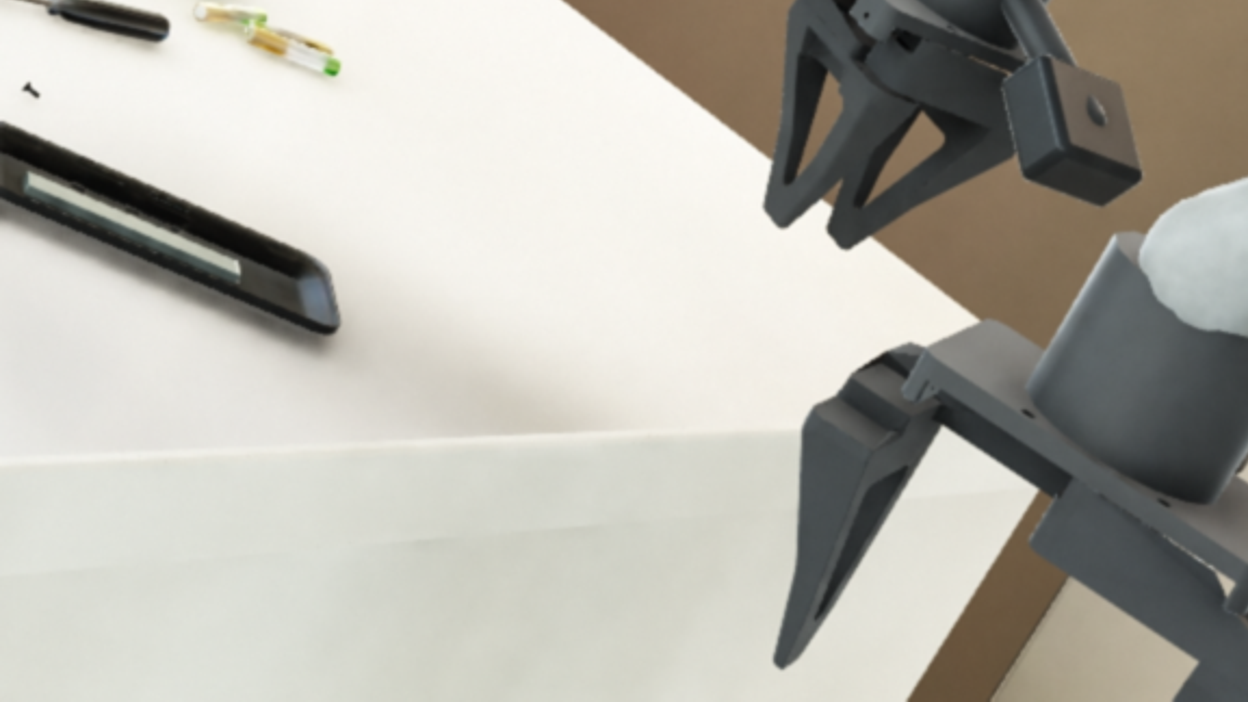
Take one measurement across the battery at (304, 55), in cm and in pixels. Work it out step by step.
Actual size ≈ 4.2 cm
Edges: (247, 33), (339, 69)
Size in pixels = √((339 − 247)² + (69 − 33)²) = 99 px
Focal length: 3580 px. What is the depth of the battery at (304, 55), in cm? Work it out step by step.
Distance from the camera = focal length × actual size / size in pixels = 3580 × 4.2 / 99 = 151.9 cm
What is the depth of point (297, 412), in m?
1.136
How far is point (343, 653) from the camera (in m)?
1.224
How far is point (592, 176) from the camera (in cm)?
154.3
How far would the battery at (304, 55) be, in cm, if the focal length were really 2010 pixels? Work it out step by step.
Distance from the camera = focal length × actual size / size in pixels = 2010 × 4.2 / 99 = 85.3 cm
